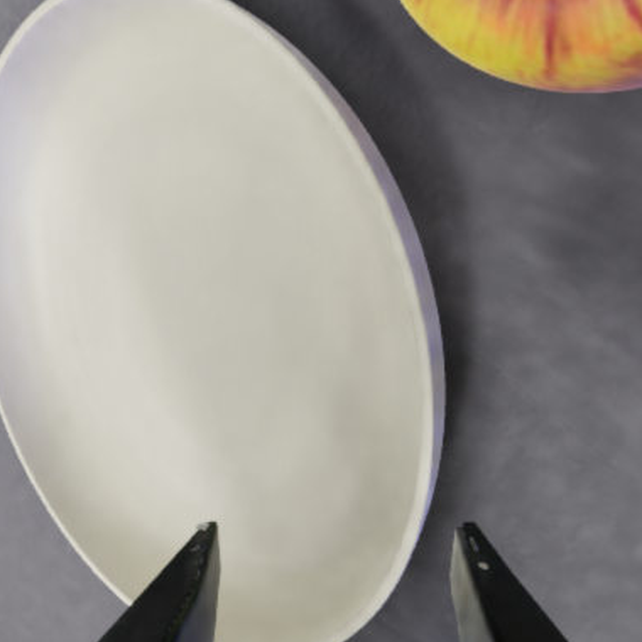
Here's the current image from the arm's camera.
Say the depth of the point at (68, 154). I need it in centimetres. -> 28.8cm
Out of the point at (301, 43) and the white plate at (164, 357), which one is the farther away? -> The white plate at (164, 357)
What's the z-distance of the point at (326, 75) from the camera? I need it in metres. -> 0.215m
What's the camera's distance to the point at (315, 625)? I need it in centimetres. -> 23.8cm
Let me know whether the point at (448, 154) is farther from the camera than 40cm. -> No
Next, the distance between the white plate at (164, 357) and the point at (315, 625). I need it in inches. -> 3.9in
